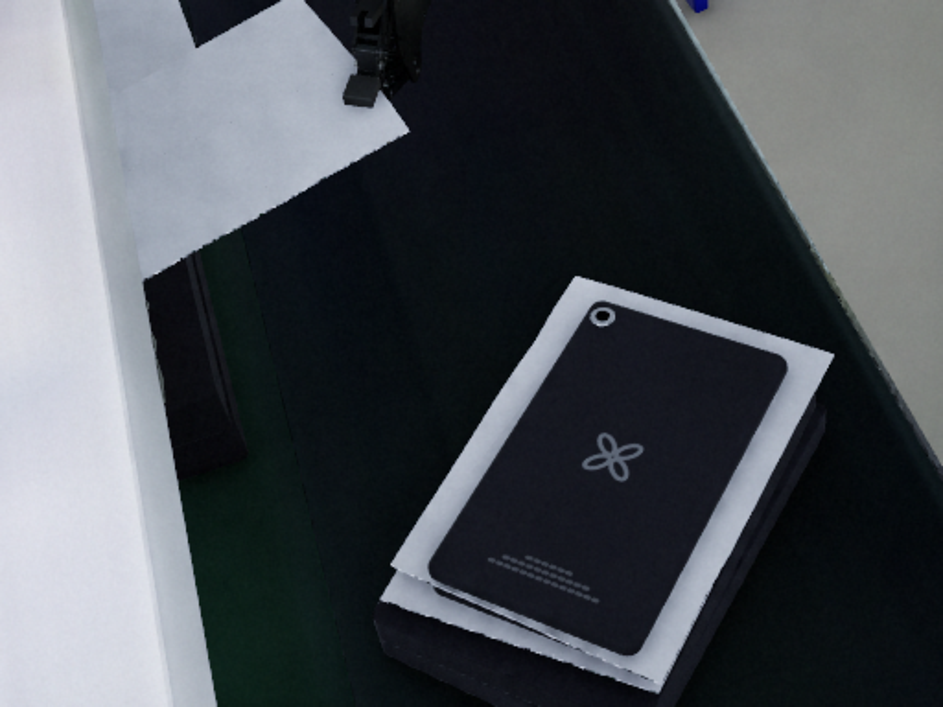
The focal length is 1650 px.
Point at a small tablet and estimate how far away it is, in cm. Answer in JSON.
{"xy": [610, 547], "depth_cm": 85.3}
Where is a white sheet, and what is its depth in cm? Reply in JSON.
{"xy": [780, 426], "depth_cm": 90.2}
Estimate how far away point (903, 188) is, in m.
2.136
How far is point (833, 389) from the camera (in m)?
0.999
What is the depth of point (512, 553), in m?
0.858
